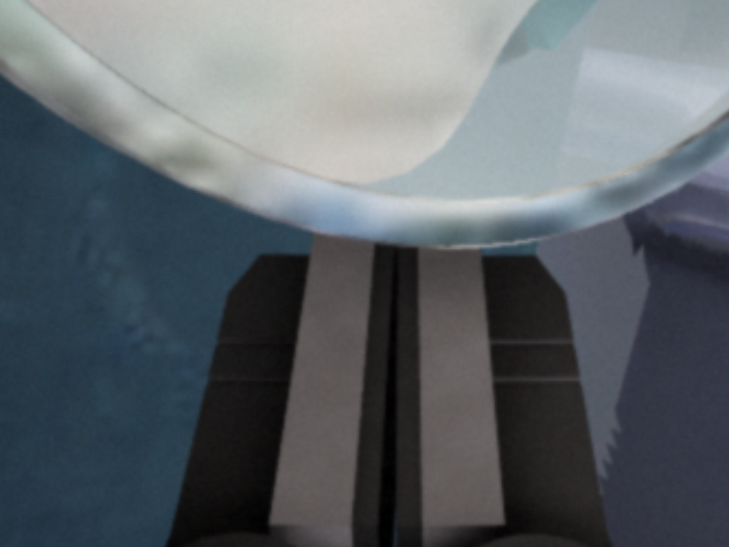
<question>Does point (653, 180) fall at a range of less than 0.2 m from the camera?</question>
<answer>Yes</answer>
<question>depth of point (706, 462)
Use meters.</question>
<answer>Roughly 0.464 m</answer>
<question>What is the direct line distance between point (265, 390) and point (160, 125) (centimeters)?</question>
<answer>Roughly 2.4 cm</answer>
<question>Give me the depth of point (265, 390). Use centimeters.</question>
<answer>Roughly 8.0 cm</answer>
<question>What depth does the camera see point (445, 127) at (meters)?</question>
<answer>Roughly 0.074 m</answer>
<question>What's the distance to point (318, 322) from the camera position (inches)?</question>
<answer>Roughly 3.2 in</answer>
